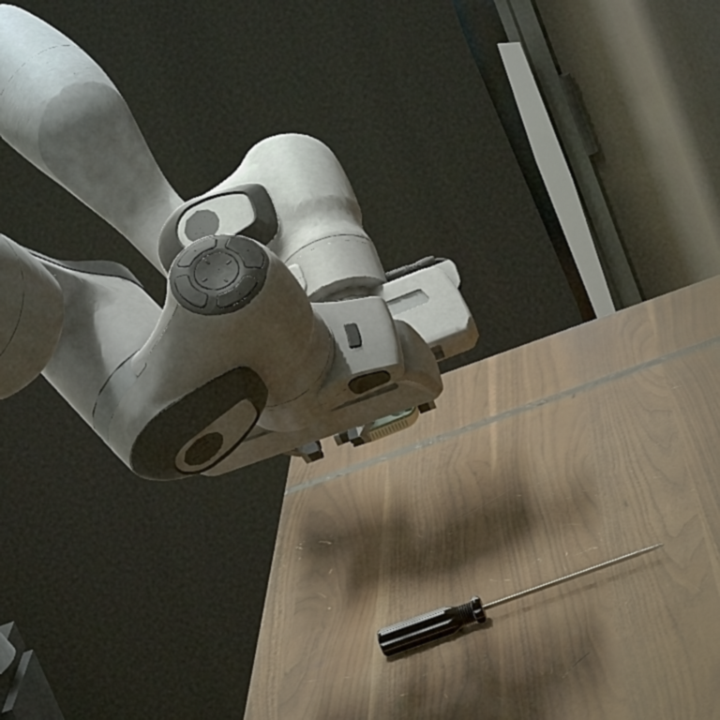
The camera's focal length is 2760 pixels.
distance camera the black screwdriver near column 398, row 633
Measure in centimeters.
~218 cm
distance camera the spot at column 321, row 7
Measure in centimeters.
~392 cm
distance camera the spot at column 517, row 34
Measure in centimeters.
~395 cm
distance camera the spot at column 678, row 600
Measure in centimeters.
~208 cm
